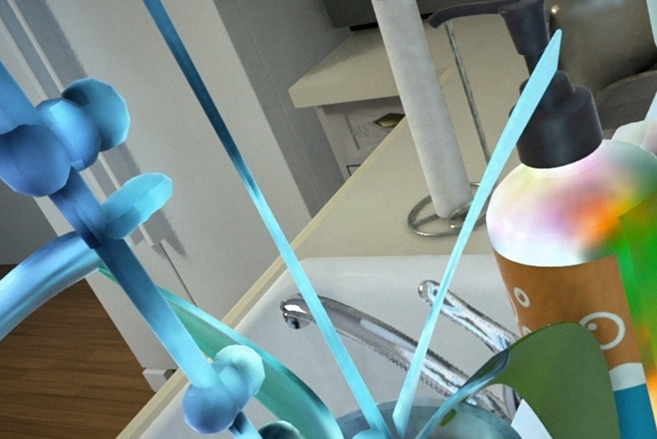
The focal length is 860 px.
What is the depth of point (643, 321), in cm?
29.1
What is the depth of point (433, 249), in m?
1.058
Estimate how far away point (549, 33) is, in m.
1.141
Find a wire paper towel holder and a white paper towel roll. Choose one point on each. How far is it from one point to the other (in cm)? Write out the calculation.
Wire paper towel holder: pixel (485, 154), depth ≈ 109.9 cm
White paper towel roll: pixel (447, 177), depth ≈ 106.9 cm
Offset across the image ≈ 5.9 cm
Depth offset = 109.9 − 106.9 = 3.0 cm
Distance = √(offset across the image² + depth offset²) = √(5.9² + 3.0²) = 6.6 cm
